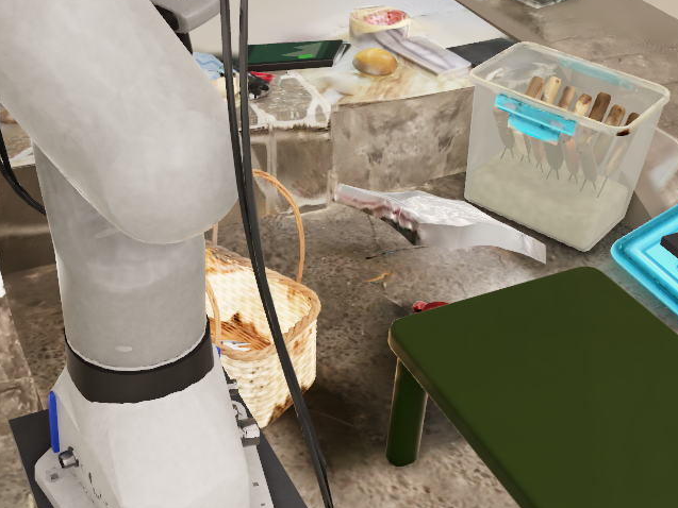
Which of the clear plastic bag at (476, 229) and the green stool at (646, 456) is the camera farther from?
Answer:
the clear plastic bag
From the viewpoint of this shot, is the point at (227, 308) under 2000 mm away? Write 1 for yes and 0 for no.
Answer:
1
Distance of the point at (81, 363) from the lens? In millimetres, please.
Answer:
756 mm
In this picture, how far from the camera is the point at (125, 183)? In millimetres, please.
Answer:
578 mm
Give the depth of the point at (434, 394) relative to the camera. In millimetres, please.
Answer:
960 mm
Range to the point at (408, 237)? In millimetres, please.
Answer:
1248 mm
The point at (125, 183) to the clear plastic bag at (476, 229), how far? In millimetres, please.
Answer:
756 mm
